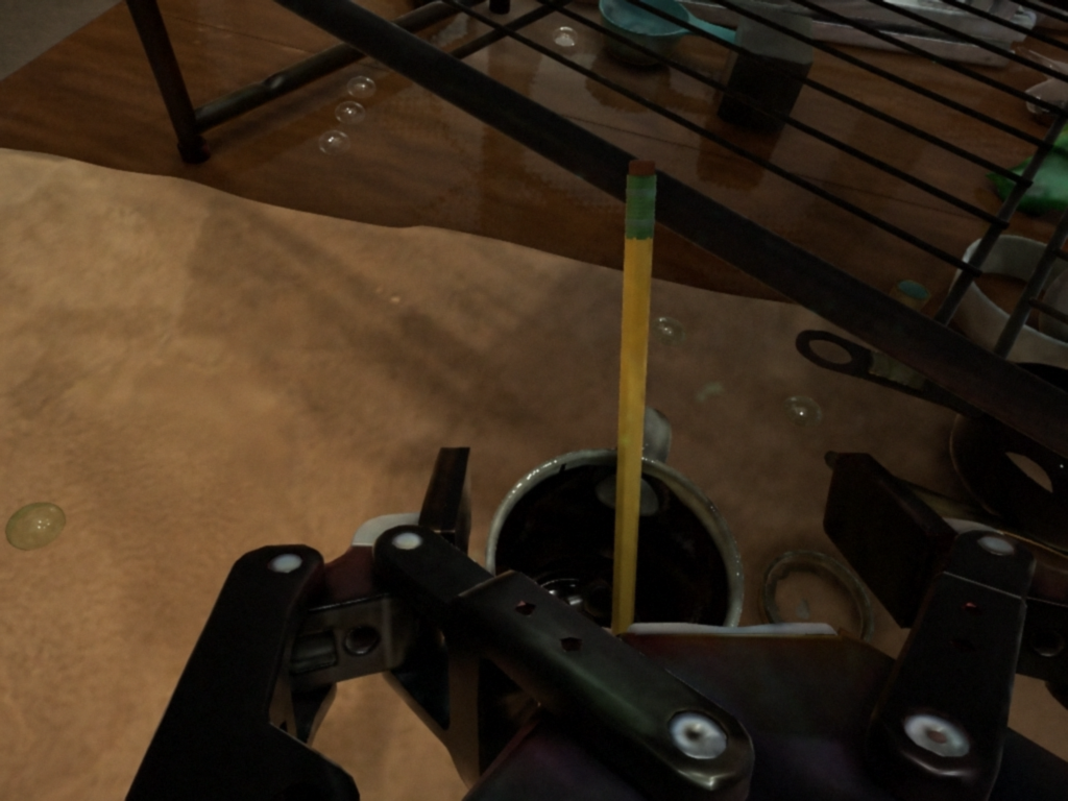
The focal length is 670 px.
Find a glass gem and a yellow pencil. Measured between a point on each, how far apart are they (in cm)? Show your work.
Glass gem: pixel (807, 415), depth ≈ 33.1 cm
Yellow pencil: pixel (636, 211), depth ≈ 17.3 cm
Difference in the image plane ≈ 12.2 cm
Depth difference = 33.1 − 17.3 = 15.8 cm
Total distance = √(difference in the image plane² + depth difference²) = √(12.2² + 15.8²) = 20.0 cm
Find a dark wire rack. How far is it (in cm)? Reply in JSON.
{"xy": [884, 320], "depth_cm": 18.2}
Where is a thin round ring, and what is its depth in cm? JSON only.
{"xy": [864, 620], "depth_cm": 27.4}
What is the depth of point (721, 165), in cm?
46.1
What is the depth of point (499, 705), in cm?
9.6
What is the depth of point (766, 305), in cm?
37.9
